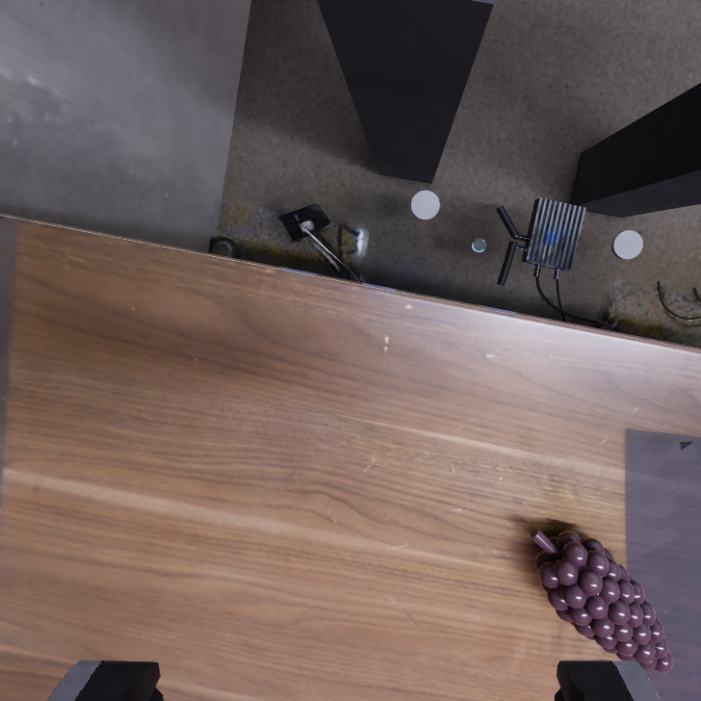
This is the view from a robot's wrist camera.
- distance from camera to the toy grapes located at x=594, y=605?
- Close to 13.0 in.
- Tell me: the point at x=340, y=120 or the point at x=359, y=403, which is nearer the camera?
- The point at x=359, y=403 sits closer.
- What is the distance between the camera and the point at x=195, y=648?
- It's about 17.8 in away.
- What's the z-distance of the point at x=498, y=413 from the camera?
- It's roughly 14.6 in from the lens.
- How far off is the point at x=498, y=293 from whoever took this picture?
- I'd estimate 46.7 in.
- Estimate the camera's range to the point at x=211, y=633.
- It's 17.6 in away.
